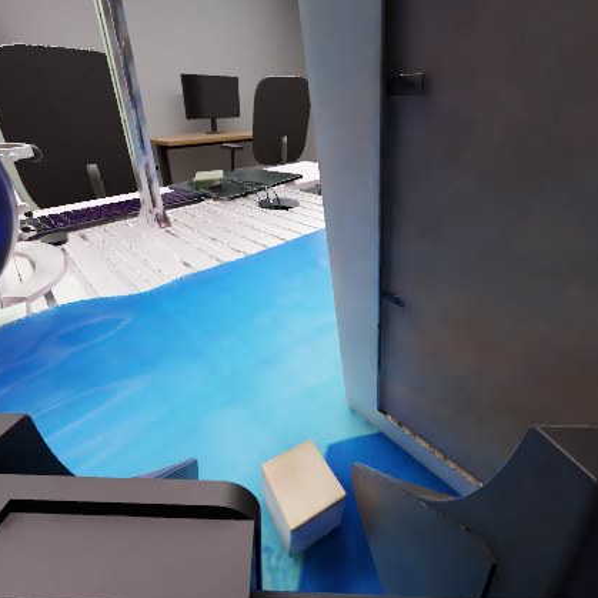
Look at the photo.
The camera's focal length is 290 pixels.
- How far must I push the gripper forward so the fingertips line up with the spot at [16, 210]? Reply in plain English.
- The along-axis distance from the fingertips to the spot at [16, 210] works out to 168 mm.
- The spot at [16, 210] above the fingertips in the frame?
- Yes.
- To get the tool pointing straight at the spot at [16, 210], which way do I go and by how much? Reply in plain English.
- Relative to where the gripper currently aims, the spot at [16, 210] lies 246 mm to the left and 105 mm up.
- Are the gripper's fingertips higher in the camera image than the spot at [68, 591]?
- Yes.
